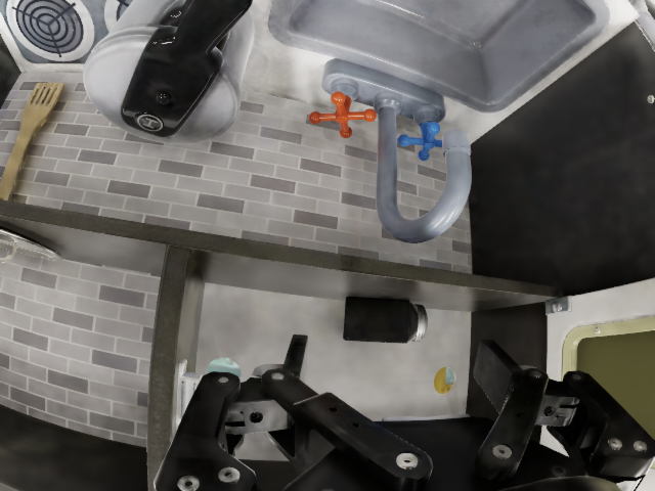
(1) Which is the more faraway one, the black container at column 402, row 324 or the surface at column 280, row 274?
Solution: the black container at column 402, row 324
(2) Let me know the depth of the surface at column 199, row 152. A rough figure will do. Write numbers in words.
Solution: twenty-nine centimetres
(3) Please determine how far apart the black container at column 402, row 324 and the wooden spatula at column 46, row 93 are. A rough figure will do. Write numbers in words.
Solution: forty-three centimetres
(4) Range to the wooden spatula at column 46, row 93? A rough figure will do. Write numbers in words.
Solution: twenty-four centimetres
